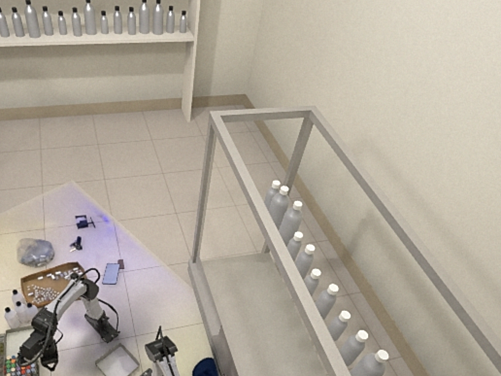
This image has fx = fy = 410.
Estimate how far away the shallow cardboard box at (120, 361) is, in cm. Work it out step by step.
Real size ≈ 15.6 cm
Edge pixels: (104, 375), (131, 353)
Size in the image = sqrt((131 - 104)^2 + (375 - 353)^2) = 35 px
Distance = focal length * real size / size in the image = 410 * 15.6 / 35 = 182.7 cm
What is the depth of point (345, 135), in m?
2.27
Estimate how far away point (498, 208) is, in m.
1.48
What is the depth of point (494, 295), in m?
1.54
